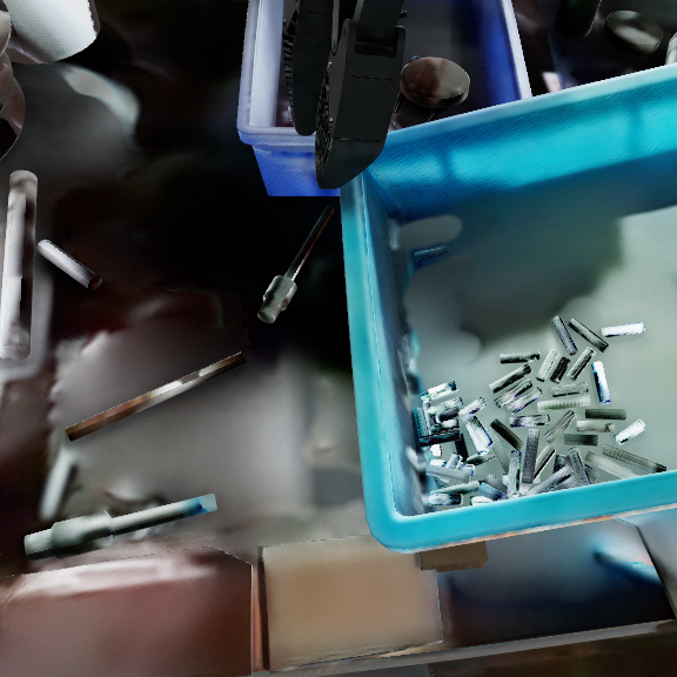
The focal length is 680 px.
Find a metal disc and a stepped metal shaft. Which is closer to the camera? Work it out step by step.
Metal disc: pixel (619, 31), depth ≈ 67.8 cm
Stepped metal shaft: pixel (104, 527), depth ≈ 33.6 cm
Depths: 33.6 < 67.8
Closer: stepped metal shaft
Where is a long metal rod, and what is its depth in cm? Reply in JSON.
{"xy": [22, 189], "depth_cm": 44.9}
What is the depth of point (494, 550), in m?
0.38
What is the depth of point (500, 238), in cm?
43.6
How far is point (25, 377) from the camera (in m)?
0.39
